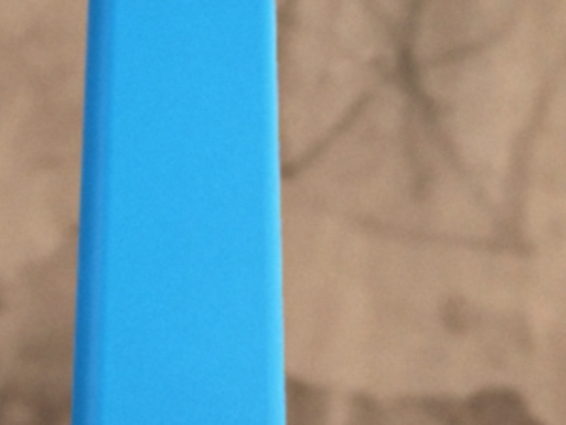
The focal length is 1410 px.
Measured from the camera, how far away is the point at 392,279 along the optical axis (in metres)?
0.199

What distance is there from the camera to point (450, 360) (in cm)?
19.5

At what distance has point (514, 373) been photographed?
0.195m

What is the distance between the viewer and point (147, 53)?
0.134 m

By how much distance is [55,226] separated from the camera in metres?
0.196

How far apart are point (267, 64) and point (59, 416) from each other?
0.069 m

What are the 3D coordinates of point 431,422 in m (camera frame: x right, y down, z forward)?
(0.020, 0.028, 0.191)

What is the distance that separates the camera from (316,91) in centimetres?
20.9

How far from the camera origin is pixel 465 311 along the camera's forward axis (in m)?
0.198

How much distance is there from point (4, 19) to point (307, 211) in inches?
2.11

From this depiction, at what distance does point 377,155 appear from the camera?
206 millimetres

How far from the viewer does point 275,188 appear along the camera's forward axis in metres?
0.133

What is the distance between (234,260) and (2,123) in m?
0.083

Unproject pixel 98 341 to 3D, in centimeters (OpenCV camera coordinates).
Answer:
(-1.6, 1.1, 12.1)

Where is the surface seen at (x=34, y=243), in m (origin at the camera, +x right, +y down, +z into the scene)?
(-0.034, 0.004, 0.194)

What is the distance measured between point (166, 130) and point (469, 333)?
7.9 centimetres
